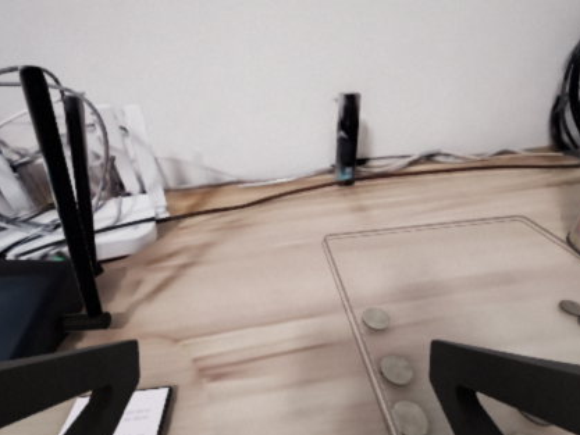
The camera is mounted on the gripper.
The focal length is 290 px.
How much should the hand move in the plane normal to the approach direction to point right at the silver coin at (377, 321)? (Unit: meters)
right by 0.08 m, down by 0.07 m

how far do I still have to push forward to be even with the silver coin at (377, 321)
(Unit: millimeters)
approximately 168 mm

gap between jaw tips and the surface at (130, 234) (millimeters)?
approximately 343 mm

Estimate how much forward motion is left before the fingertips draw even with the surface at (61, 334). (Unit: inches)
approximately 7 in

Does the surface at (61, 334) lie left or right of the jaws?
left

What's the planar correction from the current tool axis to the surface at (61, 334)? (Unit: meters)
left by 0.21 m, down by 0.08 m

